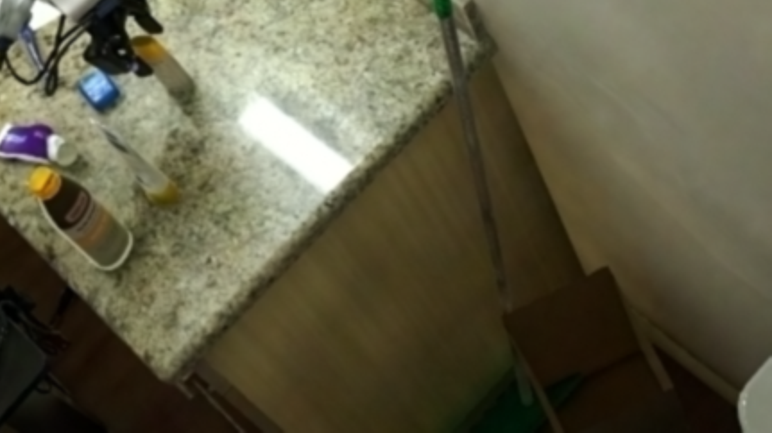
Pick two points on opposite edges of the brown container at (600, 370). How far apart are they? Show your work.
Real size ~ 18.9 cm
Edge pixels: (540, 400), (651, 347)
Size in the image = sqrt((651 - 540)**2 + (400 - 347)**2) = 123 px
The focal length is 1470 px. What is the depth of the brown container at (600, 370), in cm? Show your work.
Distance from the camera = focal length * real size / size in the image = 1470 * 18.9 / 123 = 225.9 cm
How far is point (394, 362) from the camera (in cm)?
211.2
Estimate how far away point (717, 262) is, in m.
1.78
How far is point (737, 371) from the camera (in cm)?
213.1
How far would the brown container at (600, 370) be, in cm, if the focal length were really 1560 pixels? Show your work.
Distance from the camera = focal length * real size / size in the image = 1560 * 18.9 / 123 = 239.7 cm
